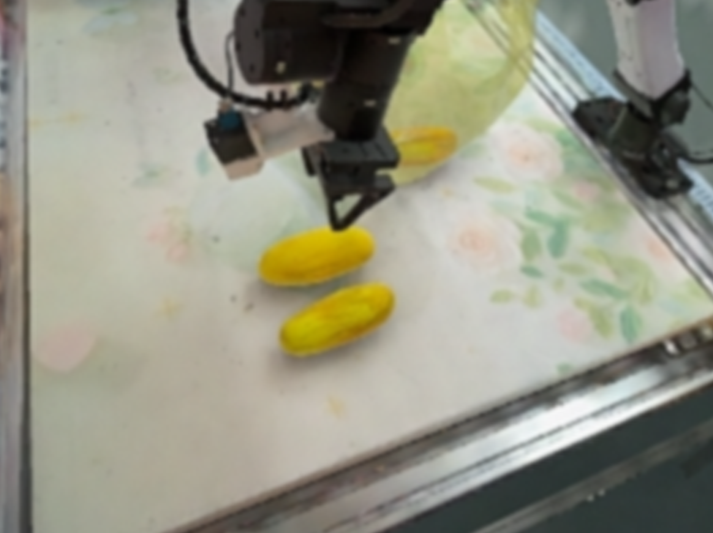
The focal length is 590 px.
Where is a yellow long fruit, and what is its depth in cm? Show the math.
Position in the image: (327, 319)
Edges: (280, 342), (394, 296)
Span in the image = sqrt((394 - 280)^2 + (342 - 296)^2) = 123 px
Actual span ≈ 11.7 cm
Depth = focal length * actual span / span in the image = 590 * 11.7 / 123 = 56.1 cm
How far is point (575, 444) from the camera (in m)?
0.612
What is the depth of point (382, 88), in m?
0.458
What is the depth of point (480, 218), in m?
0.732
